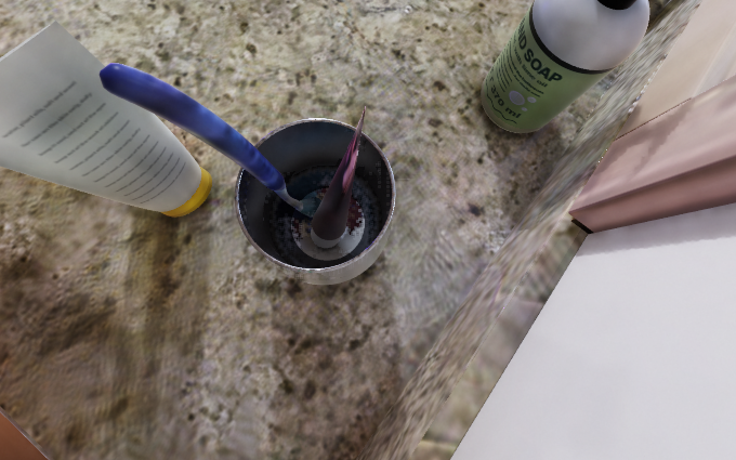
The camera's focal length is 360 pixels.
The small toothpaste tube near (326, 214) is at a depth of twenty-one centimetres.
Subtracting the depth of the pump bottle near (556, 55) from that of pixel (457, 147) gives ten centimetres.
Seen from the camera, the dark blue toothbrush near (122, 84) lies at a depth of ten centimetres.
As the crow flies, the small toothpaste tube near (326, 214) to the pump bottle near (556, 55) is seventeen centimetres.
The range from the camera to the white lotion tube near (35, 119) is fifteen centimetres.
